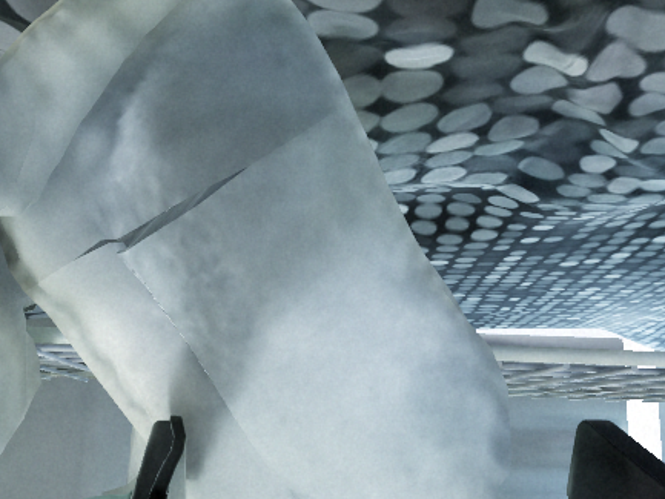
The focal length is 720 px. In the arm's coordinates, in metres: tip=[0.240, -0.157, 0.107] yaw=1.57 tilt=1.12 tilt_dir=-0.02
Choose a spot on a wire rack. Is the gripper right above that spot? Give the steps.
Wire rack: pixel (536, 378)
Spot straight below the gripper: (370, 253)
Offset right in the image ≈ 0.121 m
Offset up in the image ≈ -0.188 m
Image right, in the arm's axes = (cos(yaw), sin(yaw)) = (cos(1.57), sin(1.57)) = (0.001, 1.000)
Image up, in the arm's axes = (-sin(yaw), cos(yaw)) = (-1.000, 0.001)
Move = offset right × image right + offset up × image up = 0.121 × (0.001, 1.000) + (-0.188) × (-1.000, 0.001) = (0.188, 0.121) m
Target = tip + move = (0.240, -0.157) + (0.188, 0.121) = (0.428, -0.036) m
Length of the move = √(0.188² + 0.121²) = 0.224 m
Lined up (within 0.02 m)? 0.224 ≥ 0.02, so no
